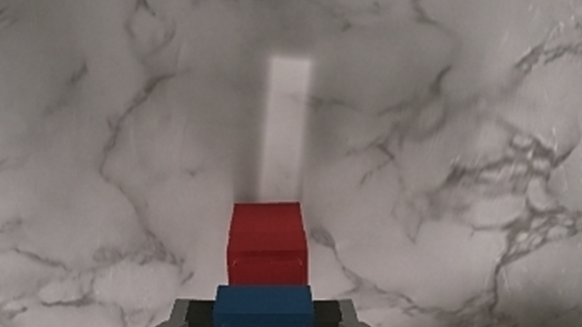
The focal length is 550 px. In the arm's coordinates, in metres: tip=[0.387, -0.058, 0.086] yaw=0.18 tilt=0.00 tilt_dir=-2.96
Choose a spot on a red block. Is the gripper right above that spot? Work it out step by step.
Red block: at (254, 207)
Where the gripper would land: (264, 286)
Offset right in the picture ~ -0.005 m
Offset up in the picture ~ 0.013 m
Picture right, in the arm's axes = (cos(yaw), sin(yaw)) = (cos(0.18), sin(0.18)) = (0.984, 0.179)
Picture up, in the arm's axes = (-sin(yaw), cos(yaw)) = (-0.179, 0.984)
Move = offset right * picture right + offset up * picture up = -0.005 * (0.984, 0.179) + 0.013 * (-0.179, 0.984) = (-0.007, 0.012) m
Target = tip + move = (0.387, -0.058) + (-0.007, 0.012) = (0.380, -0.046) m
Length of the move = sqrt((-0.007)**2 + 0.012**2) = 0.014 m
Lined up (within 0.02 m)? 0.014 < 0.02, so yes
